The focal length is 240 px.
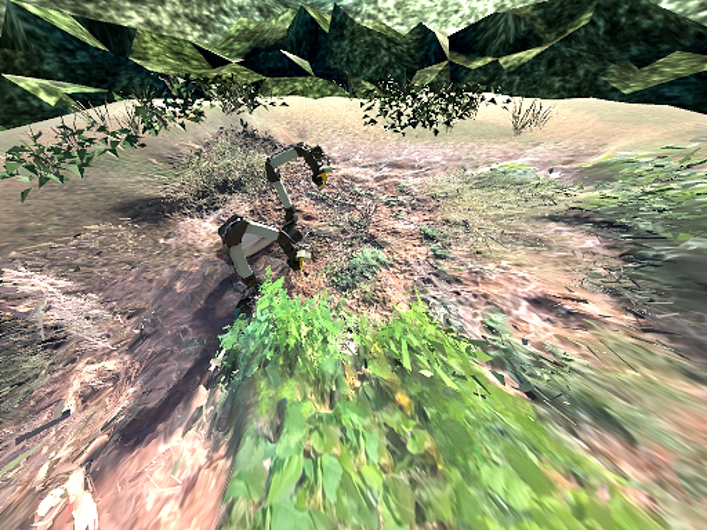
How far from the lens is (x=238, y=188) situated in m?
2.39

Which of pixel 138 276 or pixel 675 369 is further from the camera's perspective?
pixel 138 276

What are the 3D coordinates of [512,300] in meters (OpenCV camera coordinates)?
(0.795, 0.176, 1.213)

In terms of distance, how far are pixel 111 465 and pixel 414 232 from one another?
5.820 ft

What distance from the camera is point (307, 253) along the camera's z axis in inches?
52.81

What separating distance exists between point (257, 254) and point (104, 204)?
4.176 feet

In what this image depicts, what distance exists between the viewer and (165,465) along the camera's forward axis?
0.79 metres

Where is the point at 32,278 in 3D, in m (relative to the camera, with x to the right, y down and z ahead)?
(-1.174, 0.048, 0.889)

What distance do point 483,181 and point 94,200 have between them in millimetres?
3163

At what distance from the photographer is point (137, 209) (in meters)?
1.72

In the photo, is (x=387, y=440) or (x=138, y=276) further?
(x=138, y=276)

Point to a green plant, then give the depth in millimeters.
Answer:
[420, 301], 983 millimeters

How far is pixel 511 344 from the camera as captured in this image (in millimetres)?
996

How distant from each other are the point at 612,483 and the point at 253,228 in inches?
59.05

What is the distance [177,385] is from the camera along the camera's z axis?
1006mm

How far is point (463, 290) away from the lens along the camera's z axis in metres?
1.26

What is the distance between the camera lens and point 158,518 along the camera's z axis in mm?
697

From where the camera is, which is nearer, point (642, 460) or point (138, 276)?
point (642, 460)
